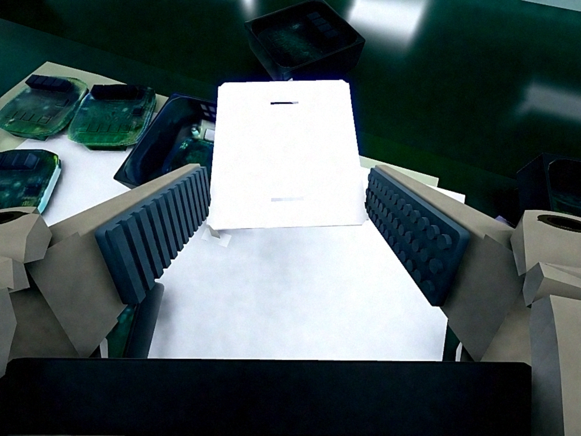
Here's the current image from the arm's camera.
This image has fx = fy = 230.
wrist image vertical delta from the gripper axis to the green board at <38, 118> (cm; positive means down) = -2.1
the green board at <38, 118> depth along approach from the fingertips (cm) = 16.3
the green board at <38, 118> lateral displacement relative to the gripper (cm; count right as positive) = -26.5
